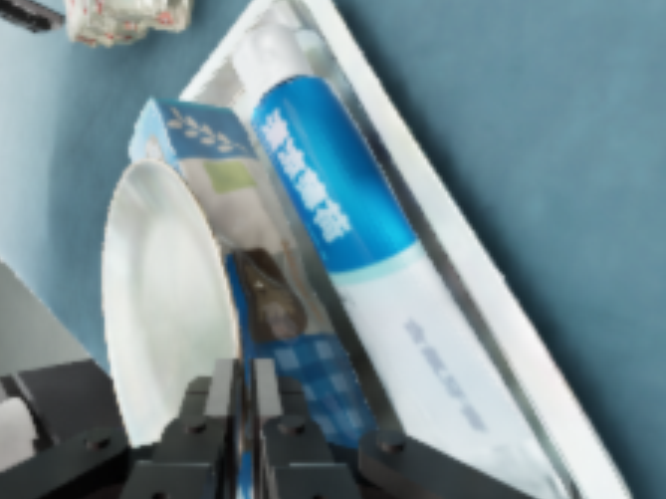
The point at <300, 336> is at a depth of 21.4 centimeters.
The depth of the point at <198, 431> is 10.8 centimeters.
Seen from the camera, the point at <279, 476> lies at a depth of 8.8 centimeters.
